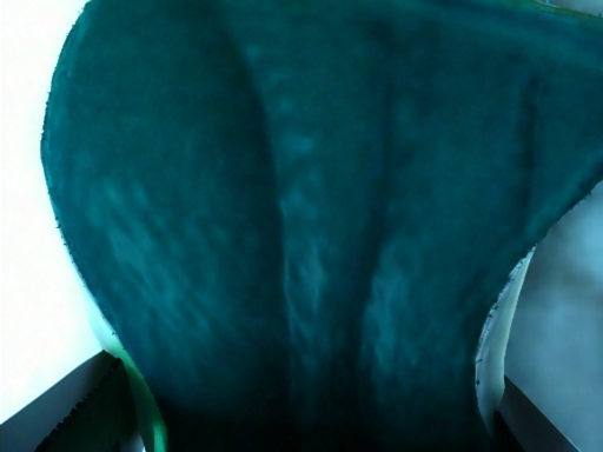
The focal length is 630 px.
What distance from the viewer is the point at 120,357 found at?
0.086 metres

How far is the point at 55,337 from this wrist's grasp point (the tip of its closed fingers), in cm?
4.5

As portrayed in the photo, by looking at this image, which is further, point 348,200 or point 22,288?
point 22,288

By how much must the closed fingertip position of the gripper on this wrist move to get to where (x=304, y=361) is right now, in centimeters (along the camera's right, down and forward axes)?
(0.1, -0.9, -2.9)

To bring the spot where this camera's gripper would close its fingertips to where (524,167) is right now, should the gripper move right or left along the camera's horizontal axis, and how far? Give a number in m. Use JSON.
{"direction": "right", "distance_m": 0.024}

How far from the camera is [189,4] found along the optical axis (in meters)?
0.073

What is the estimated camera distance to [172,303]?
0.233ft

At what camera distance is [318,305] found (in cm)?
6.9

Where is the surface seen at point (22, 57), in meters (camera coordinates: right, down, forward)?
(-0.049, -0.029, 0.110)

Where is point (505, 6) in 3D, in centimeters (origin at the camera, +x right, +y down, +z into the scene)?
(2.2, -2.3, 6.7)

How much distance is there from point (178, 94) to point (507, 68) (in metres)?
0.036

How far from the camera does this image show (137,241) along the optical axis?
0.234ft

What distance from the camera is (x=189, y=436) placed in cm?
7.4

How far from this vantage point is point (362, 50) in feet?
0.225

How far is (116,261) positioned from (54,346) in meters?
0.049

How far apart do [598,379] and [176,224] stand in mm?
71

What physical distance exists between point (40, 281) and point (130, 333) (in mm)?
46

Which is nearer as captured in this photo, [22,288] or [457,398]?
[457,398]

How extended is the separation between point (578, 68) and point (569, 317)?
4.7 cm

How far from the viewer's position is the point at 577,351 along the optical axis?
0.099 metres

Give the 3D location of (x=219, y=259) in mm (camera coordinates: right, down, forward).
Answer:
(-9, 4, 70)

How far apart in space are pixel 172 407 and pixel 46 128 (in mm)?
36

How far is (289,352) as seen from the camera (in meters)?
0.072

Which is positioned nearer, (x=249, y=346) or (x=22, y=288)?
(x=249, y=346)
